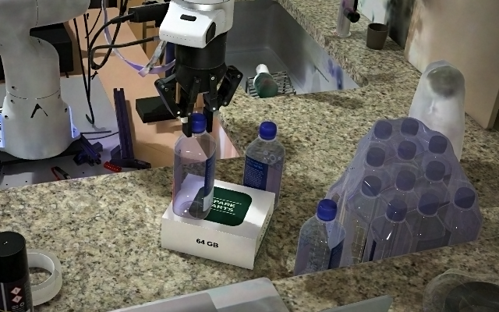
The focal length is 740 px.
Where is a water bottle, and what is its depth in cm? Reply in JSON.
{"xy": [264, 175], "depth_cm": 128.9}
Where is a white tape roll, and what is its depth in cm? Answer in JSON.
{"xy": [33, 256], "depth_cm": 118.0}
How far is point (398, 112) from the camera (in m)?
1.711
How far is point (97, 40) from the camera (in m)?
2.143
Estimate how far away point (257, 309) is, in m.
0.977
